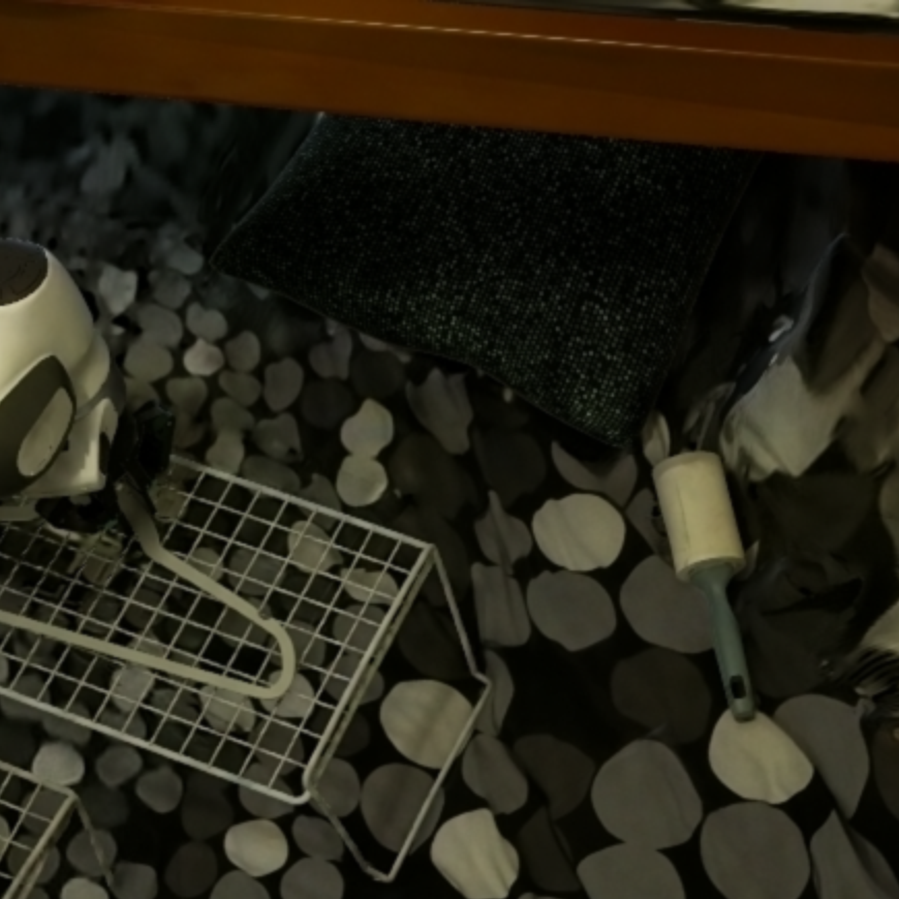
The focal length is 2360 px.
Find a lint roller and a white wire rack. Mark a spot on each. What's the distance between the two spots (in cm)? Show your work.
Lint roller: at (693, 552), depth ≈ 201.6 cm
White wire rack: at (313, 794), depth ≈ 185.8 cm
Gap in the image plane ≈ 36.3 cm
Depth gap = 201.6 - 185.8 = 15.8 cm
Total distance = √(gap in the image plane² + depth gap²) = √(36.3² + 15.8²) = 39.6 cm
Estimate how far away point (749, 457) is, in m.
2.067
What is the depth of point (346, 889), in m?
1.975
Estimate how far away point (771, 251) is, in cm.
223.9
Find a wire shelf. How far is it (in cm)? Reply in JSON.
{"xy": [67, 809], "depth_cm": 183.6}
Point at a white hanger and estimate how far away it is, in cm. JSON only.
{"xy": [139, 519], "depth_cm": 196.5}
